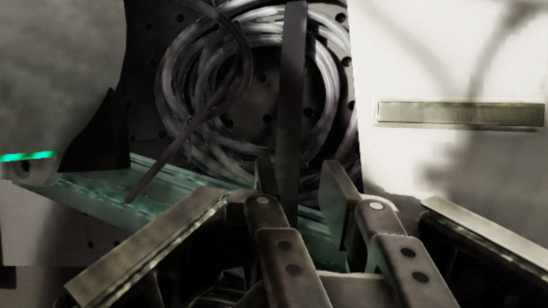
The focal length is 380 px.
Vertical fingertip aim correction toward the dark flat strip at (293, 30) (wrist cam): up
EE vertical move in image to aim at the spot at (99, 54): up
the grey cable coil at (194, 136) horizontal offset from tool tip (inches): 2.1 left
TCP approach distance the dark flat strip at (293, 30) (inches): 2.1
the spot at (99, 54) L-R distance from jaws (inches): 4.0 left
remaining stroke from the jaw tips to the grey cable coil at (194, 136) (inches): 2.7
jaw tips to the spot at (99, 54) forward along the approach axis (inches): 1.9
